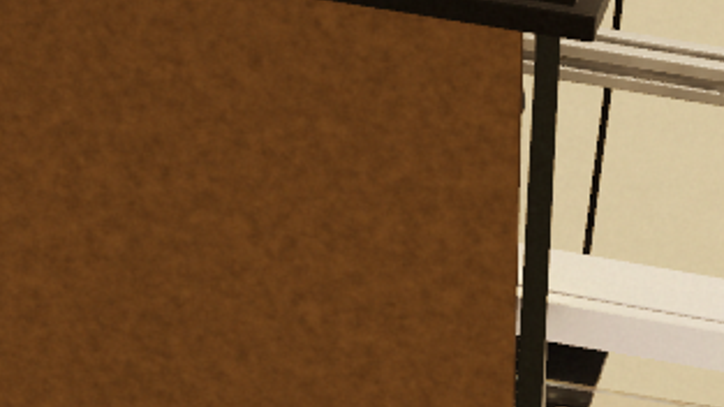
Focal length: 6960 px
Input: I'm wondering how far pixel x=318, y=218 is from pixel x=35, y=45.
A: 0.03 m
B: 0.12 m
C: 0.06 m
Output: B
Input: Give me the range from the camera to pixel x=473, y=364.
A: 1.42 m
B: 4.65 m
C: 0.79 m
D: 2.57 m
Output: D
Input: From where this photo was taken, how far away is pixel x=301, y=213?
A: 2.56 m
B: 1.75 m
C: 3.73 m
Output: A
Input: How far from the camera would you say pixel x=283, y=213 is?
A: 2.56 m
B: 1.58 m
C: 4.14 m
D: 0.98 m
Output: A
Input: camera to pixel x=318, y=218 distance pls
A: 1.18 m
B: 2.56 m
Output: B
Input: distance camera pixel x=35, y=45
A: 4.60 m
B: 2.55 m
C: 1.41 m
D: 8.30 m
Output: B
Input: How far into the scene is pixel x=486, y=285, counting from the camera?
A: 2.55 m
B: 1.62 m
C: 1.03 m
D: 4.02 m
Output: A
